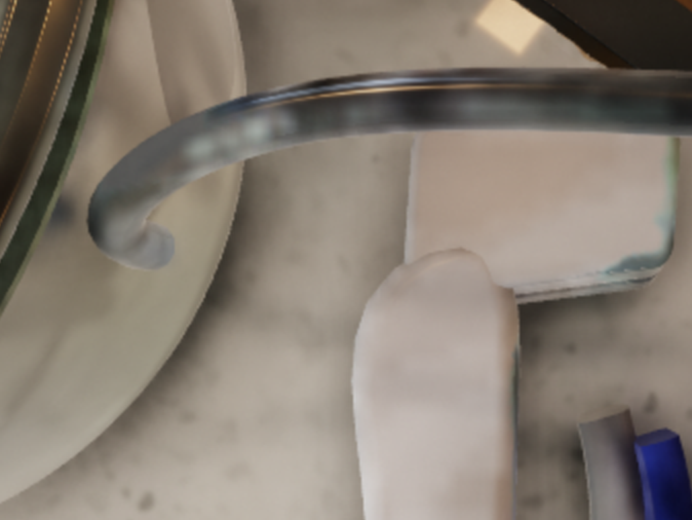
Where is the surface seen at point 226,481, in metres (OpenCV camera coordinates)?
(-0.022, 0.041, 0.195)

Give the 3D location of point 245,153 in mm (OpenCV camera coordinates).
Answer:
(-10, -10, 102)

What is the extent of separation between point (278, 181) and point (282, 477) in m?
0.055

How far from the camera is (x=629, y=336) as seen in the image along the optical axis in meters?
0.191

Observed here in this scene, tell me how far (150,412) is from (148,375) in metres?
0.016

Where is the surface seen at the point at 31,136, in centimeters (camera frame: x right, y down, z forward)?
(-2.5, -1.0, 8.5)

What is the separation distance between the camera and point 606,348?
0.628ft

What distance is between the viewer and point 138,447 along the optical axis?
0.644ft

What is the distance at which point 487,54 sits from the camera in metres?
0.197

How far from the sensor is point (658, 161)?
17.4 centimetres

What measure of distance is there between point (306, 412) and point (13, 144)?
0.387 feet

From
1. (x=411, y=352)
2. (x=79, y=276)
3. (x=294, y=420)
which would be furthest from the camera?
(x=294, y=420)

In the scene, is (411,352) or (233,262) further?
(233,262)

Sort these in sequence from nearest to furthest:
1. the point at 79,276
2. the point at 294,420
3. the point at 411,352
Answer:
the point at 79,276 → the point at 411,352 → the point at 294,420

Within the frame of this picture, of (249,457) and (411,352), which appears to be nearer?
(411,352)

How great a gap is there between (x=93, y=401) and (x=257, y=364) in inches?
1.55

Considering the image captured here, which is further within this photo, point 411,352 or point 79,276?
point 411,352

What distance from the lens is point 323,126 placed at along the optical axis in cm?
9.9

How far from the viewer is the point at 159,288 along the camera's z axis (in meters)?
0.160

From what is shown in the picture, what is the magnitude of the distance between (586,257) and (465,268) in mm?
21

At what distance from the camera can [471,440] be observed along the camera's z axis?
0.172 metres

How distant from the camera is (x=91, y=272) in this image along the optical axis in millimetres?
129
